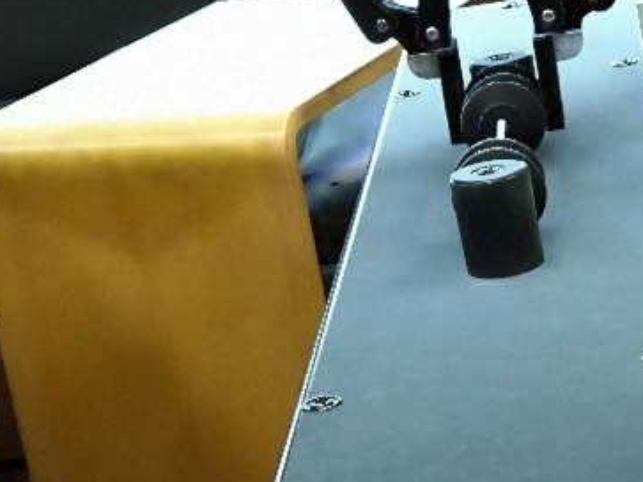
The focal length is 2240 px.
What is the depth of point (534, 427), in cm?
59.3
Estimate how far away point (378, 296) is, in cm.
72.2
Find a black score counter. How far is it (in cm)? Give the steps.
Pixel: (512, 233)
Edges: (486, 161), (509, 276)
Span in the image = √((509 − 486)² + (276 − 161)²) = 117 px
Real span ≈ 3.9 cm
Distance from the camera = focal length × real span ÷ span in the image = 2240 × 3.9 ÷ 117 = 74.7 cm
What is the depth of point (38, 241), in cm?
209.7
